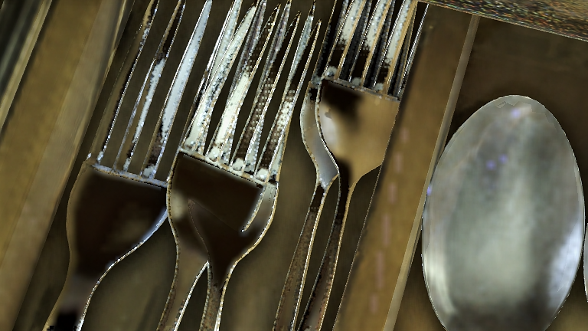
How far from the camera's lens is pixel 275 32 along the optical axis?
17.61 inches

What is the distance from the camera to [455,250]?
41.7cm

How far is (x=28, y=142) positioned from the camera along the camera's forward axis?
0.403 m

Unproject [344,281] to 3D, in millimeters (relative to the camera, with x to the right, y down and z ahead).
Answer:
(13, 29, 419)

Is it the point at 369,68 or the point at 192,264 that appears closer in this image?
the point at 192,264

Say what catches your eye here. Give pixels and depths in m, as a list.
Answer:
- silver fork [213, 235]: 0.413 m
- silver spoon [478, 254]: 0.418 m
- table fork [342, 107]: 0.426 m

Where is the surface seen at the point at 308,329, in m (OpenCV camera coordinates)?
(0.003, 0.039, 0.395)

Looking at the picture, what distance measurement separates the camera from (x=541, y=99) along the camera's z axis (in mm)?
438

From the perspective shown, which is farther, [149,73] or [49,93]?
[149,73]

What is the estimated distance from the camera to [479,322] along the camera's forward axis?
40.8cm

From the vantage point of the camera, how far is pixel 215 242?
0.411 m

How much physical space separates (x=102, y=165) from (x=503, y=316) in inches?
4.37

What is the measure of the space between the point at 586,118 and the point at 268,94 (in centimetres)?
8.4

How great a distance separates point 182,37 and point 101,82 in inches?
1.01

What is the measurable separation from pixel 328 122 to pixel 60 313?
83 mm

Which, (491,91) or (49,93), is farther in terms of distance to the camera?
(491,91)

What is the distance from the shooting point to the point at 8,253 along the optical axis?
395mm

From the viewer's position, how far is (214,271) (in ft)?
1.332
